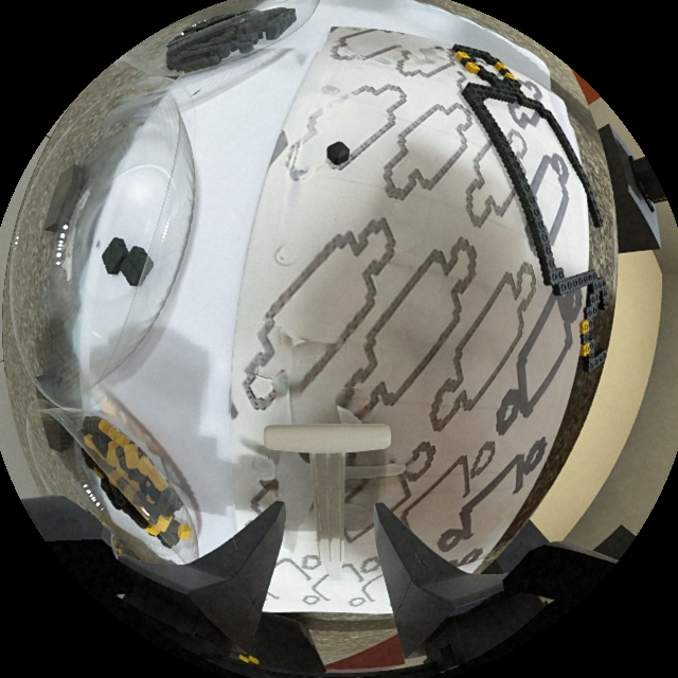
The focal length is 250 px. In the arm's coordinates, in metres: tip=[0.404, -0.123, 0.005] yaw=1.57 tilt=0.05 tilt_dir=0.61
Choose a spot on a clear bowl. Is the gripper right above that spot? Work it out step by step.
Clear bowl: at (110, 191)
Spot straight below the gripper: (329, 502)
Gap right in the picture ≈ -0.142 m
Gap up in the picture ≈ 0.175 m
Picture right, in the arm's axes = (cos(yaw), sin(yaw)) = (cos(1.57), sin(1.57)) = (0.001, 1.000)
Picture up, in the arm's axes = (-sin(yaw), cos(yaw)) = (-1.000, 0.001)
Move = gap right × picture right + gap up × picture up = -0.142 × (0.001, 1.000) + 0.175 × (-1.000, 0.001) = (-0.175, -0.142) m
New position = tip + move = (0.404, -0.123) + (-0.175, -0.142) = (0.229, -0.265) m
Distance to move = √((-0.175)² + (-0.142)²) = 0.225 m
Lined up (within 0.02 m)? 0.225 ≥ 0.02, so no
